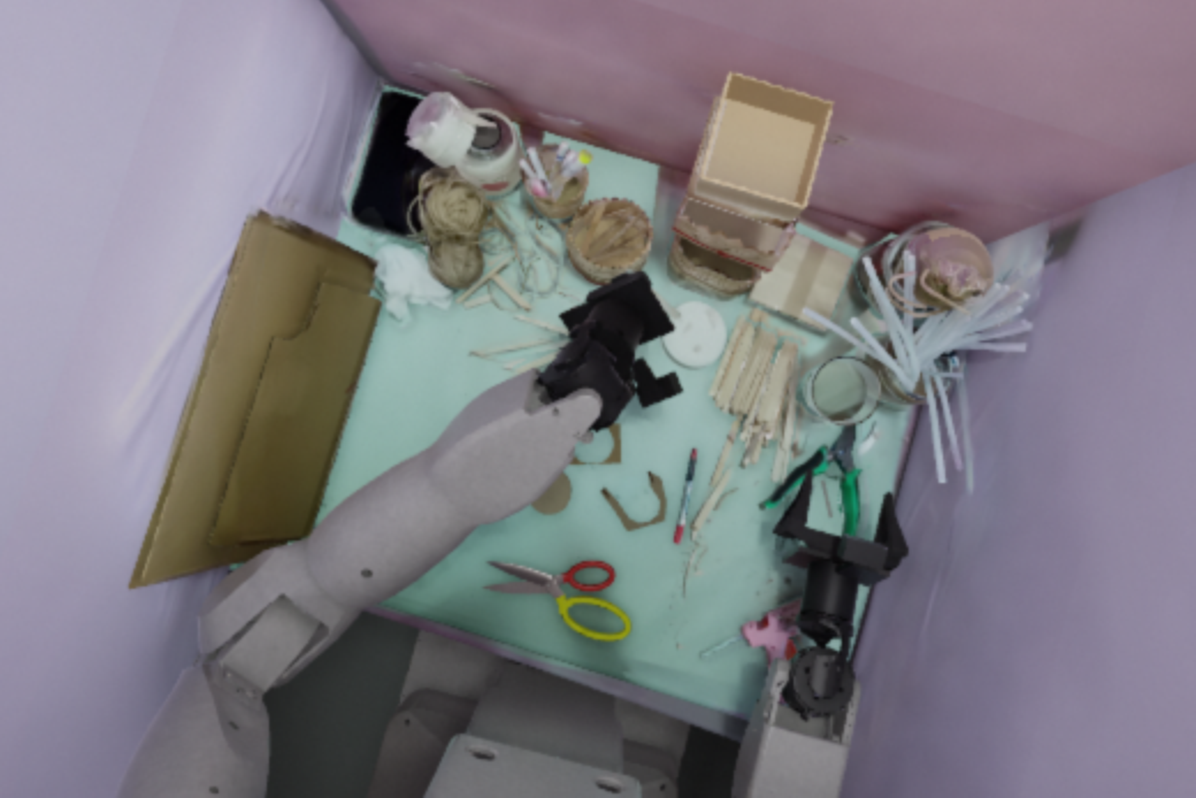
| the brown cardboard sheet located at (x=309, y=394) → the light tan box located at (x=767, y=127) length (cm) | 61 |
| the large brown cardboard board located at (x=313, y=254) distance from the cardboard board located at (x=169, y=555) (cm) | 34 |
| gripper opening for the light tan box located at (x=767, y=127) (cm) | 11 |
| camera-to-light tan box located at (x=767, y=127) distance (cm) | 91 |
